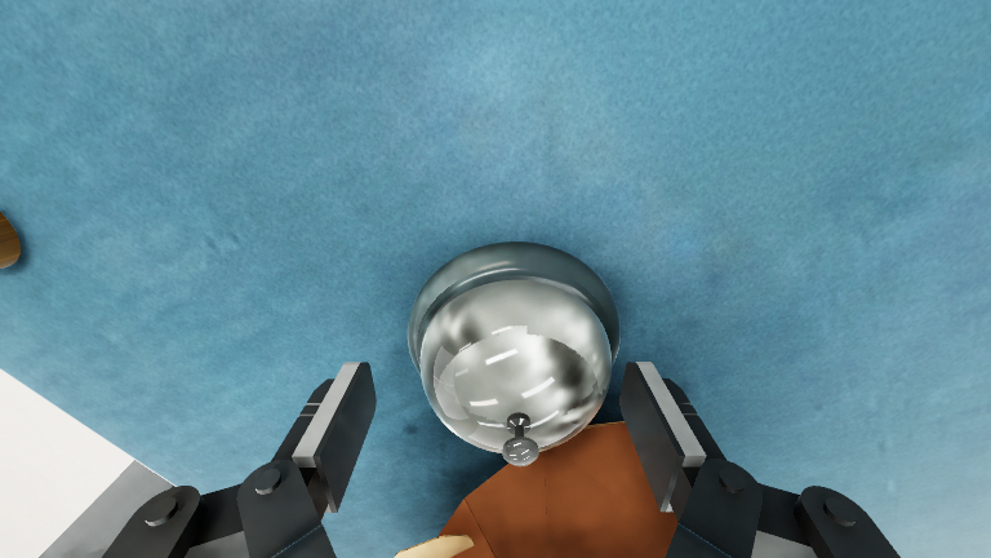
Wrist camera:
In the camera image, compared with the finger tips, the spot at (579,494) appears lower.
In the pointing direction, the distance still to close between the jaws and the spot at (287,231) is 0.017 meters.
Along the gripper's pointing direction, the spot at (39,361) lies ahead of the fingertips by 0.018 meters.
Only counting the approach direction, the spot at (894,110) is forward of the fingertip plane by 0.016 meters.
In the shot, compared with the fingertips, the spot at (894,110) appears higher.
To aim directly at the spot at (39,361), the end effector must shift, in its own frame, down.
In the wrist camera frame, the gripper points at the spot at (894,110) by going up.
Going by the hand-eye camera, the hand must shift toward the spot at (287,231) up.
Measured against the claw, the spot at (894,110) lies right.
